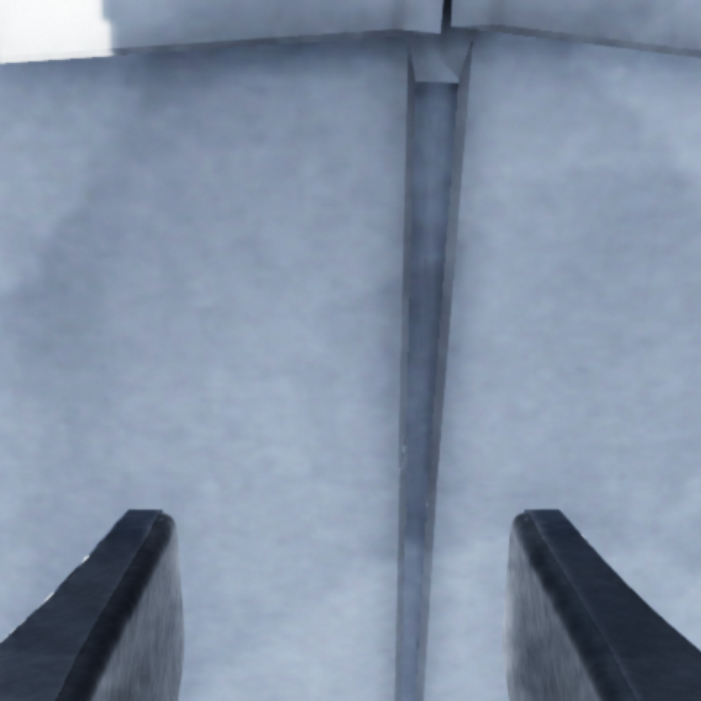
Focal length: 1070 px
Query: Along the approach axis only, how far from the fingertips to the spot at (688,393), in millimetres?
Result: approx. 34 mm
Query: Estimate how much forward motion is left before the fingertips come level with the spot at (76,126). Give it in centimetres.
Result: approx. 3.3 cm
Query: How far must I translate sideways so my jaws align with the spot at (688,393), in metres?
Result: 0.052 m to the right
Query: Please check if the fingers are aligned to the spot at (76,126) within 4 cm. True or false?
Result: false
